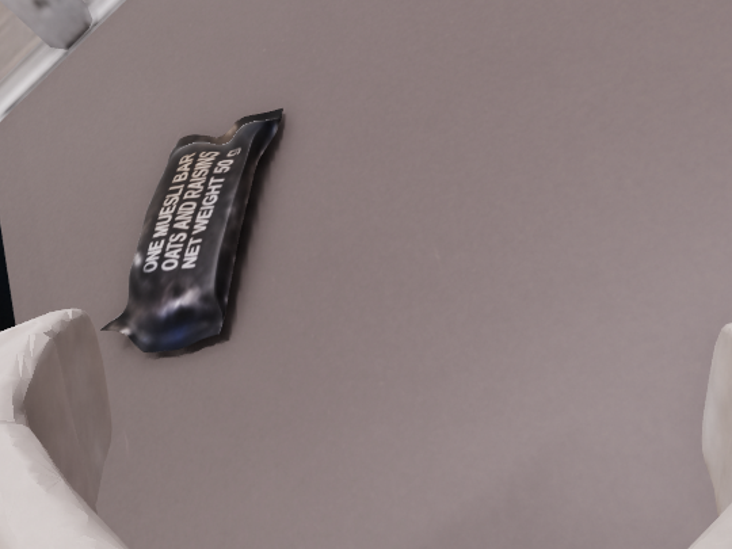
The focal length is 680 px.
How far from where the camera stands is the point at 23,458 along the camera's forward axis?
6.4 centimetres

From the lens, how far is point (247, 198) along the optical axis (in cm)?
30.5

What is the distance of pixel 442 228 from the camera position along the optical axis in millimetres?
250

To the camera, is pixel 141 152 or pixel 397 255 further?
pixel 141 152

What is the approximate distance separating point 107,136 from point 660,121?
308mm

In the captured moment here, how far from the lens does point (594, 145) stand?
0.23 metres

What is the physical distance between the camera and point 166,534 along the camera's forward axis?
25.3 cm

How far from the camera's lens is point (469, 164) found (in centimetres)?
25.7

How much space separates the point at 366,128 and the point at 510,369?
133 mm

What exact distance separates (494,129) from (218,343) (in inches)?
5.48

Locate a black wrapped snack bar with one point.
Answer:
(168,258)

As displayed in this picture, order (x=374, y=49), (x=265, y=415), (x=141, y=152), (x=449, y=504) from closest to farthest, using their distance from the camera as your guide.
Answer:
(x=449, y=504) < (x=265, y=415) < (x=374, y=49) < (x=141, y=152)

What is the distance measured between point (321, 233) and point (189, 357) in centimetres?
7.6

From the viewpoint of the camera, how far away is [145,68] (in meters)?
0.42

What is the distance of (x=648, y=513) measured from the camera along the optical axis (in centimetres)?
17.2

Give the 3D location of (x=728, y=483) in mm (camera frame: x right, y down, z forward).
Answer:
(57, 33, 103)

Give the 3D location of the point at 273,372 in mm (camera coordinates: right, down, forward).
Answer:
(-35, 37, 262)

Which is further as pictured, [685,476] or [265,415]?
[265,415]
